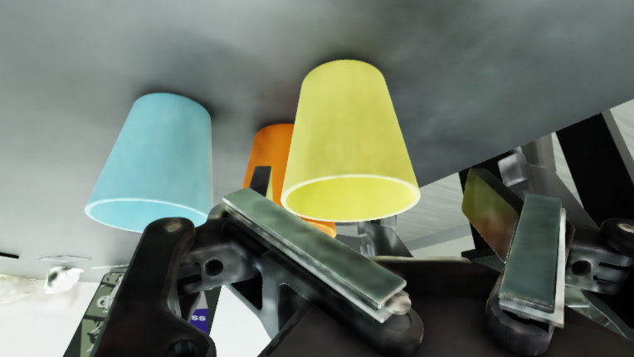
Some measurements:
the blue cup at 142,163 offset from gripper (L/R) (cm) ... left: 12.4
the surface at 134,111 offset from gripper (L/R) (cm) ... left: 14.1
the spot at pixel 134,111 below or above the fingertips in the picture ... above
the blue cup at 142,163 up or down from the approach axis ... down
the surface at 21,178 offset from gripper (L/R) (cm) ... left: 32.6
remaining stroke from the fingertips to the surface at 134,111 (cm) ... 8.5
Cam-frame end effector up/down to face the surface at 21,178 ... down
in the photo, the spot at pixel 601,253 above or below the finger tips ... below
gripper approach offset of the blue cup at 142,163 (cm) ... 4.4
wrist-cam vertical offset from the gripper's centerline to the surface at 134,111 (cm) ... up: 0.9
